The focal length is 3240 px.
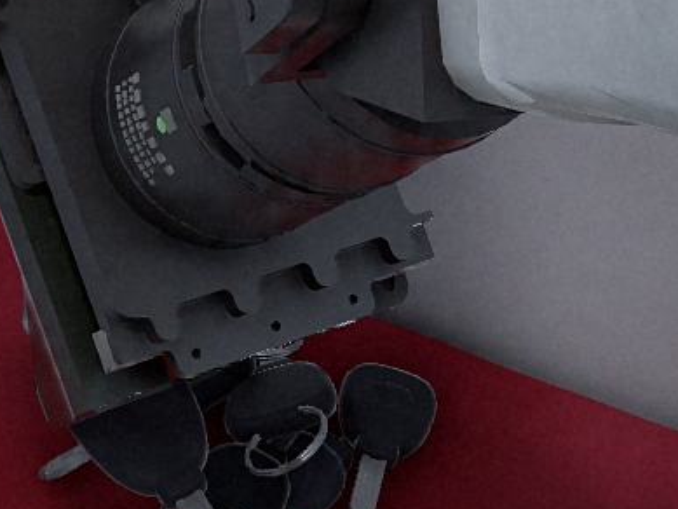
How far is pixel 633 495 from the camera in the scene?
2.874 feet

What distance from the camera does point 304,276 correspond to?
704mm

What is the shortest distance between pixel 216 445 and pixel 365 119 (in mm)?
282

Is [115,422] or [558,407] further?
[558,407]

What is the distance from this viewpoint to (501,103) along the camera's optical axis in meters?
0.506

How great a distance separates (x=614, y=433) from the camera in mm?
890

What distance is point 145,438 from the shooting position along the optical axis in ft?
2.519

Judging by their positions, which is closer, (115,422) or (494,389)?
(115,422)

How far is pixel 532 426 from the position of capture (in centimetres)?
89.0

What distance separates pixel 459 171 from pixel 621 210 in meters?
0.046

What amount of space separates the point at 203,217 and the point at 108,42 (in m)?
0.046

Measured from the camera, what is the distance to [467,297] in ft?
2.954

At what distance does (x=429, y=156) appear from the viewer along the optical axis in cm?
61.1

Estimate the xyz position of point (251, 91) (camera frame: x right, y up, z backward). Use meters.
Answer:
(-0.017, 0.031, -0.618)

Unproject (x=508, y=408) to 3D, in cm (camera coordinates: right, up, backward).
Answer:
(4.7, -4.2, -89.3)

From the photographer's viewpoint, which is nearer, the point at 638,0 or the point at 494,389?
the point at 638,0

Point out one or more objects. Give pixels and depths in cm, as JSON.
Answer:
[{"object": "large dark grey key", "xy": [140, 454], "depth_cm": 76.6}, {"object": "round black key", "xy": [387, 396], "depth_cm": 87.6}]

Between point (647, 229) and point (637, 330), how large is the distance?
0.114 feet
